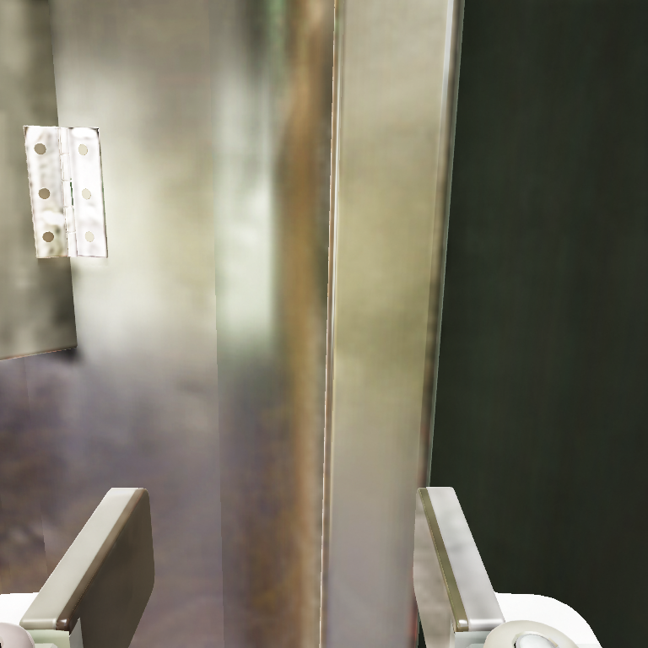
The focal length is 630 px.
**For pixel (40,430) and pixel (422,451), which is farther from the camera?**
pixel (40,430)

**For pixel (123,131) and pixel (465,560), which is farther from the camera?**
pixel (123,131)

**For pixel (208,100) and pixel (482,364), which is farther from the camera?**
pixel (482,364)

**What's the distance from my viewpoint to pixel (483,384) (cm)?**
22.1

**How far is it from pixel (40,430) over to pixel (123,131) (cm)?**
11.8

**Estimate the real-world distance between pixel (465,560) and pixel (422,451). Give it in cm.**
5.1

